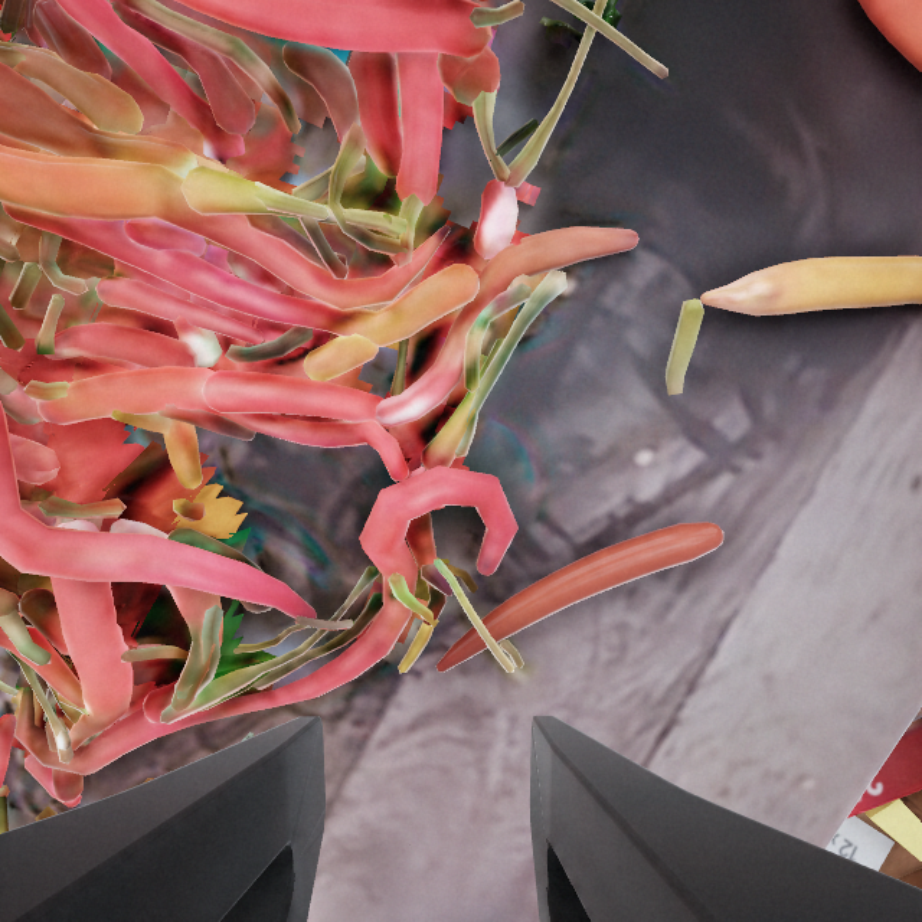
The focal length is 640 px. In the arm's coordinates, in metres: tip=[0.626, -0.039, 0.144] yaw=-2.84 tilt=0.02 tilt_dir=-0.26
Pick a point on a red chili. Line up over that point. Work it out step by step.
Red chili: pixel (428, 493)
Going straight down, the gripper lands at: (446, 586)
Error right in the picture ≈ -0.004 m
Error up in the picture ≈ 0.024 m
Picture right, in the arm's axes = (cos(yaw), sin(yaw)) = (cos(-2.84), sin(-2.84)) = (-0.955, -0.297)
Picture up, in the arm's axes = (-sin(yaw), cos(yaw)) = (0.297, -0.955)
Move = error right × picture right + error up × picture up = -0.004 × (-0.955, -0.297) + 0.024 × (0.297, -0.955) = (0.011, -0.022) m
Goal = tip + move = (0.626, -0.039) + (0.011, -0.022) = (0.637, -0.061) m
Distance to move = √(0.011² + (-0.022)²) = 0.025 m
Lined up already (within 0.02 m)? 0.025 ≥ 0.02, so no
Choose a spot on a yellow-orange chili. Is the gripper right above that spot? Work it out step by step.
Yellow-orange chili: pixel (804, 278)
Going straight down, the gripper lands at: (446, 586)
Error right in the picture ≈ 0.068 m
Error up in the picture ≈ 0.066 m
Picture right, in the arm's axes = (cos(yaw), sin(yaw)) = (cos(-2.84), sin(-2.84)) = (-0.955, -0.297)
Picture up, in the arm's axes = (-sin(yaw), cos(yaw)) = (0.297, -0.955)
Move = error right × picture right + error up × picture up = 0.068 × (-0.955, -0.297) + 0.066 × (0.297, -0.955) = (-0.045, -0.083) m
Goal = tip + move = (0.626, -0.039) + (-0.045, -0.083) = (0.581, -0.122) m
Distance to move = √((-0.045)² + (-0.083)²) = 0.094 m
Lined up (within 0.02 m)? 0.094 ≥ 0.02, so no
